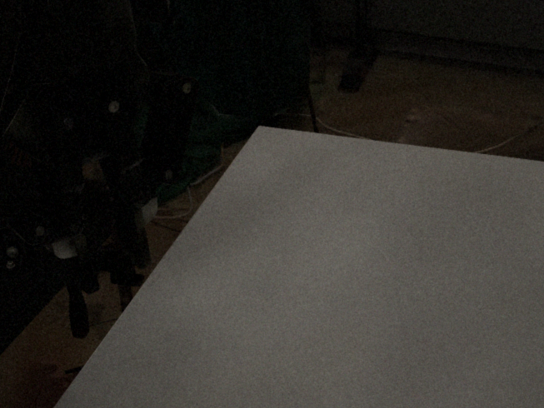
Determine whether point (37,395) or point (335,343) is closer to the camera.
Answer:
point (335,343)
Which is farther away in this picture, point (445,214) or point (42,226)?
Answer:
point (445,214)
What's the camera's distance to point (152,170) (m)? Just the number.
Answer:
0.508
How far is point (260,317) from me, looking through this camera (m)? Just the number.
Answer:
1.077
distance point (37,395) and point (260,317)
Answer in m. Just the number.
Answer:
1.100
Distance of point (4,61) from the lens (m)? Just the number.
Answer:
0.306
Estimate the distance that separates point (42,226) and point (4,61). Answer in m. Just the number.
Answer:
0.175
